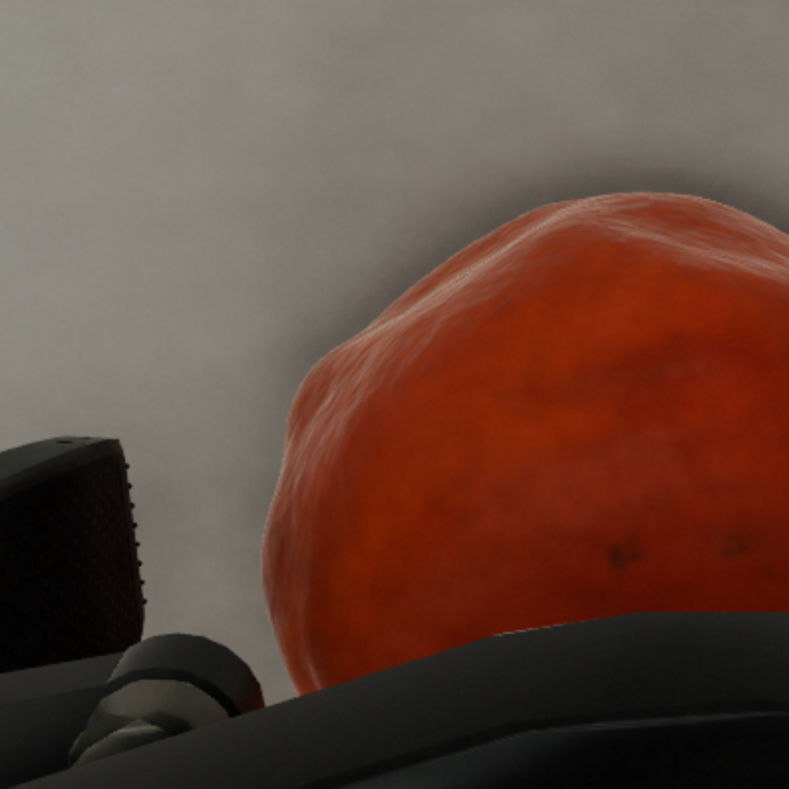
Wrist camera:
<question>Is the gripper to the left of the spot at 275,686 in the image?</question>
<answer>No.</answer>
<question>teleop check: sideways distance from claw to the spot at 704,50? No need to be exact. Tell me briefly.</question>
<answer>Estimate: 1 cm right.</answer>
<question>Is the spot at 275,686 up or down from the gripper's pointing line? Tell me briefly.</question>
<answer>Move the gripper down.</answer>
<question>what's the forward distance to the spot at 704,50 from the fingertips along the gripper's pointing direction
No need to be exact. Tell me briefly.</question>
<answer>Still 3 cm.</answer>
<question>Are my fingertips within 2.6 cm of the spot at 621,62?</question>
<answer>No.</answer>
